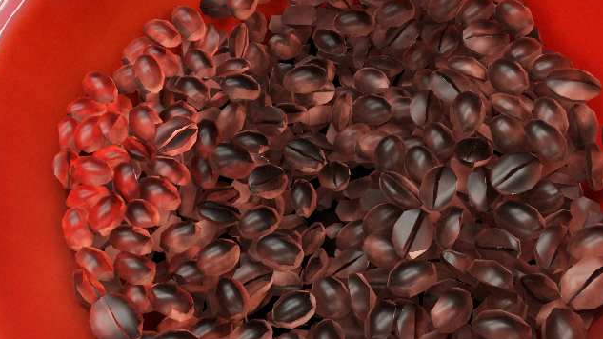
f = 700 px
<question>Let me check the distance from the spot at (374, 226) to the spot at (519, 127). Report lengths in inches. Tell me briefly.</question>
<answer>~1.5 inches</answer>
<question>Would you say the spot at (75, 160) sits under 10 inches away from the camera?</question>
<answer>yes</answer>
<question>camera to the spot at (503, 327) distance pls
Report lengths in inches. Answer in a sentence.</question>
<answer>The spot at (503, 327) sits about 5.1 inches away.</answer>
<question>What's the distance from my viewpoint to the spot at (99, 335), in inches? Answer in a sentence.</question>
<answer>It's roughly 5.8 inches from the lens.</answer>
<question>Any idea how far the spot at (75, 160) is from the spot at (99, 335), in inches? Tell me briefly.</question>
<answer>About 1.7 inches, straight-line.</answer>
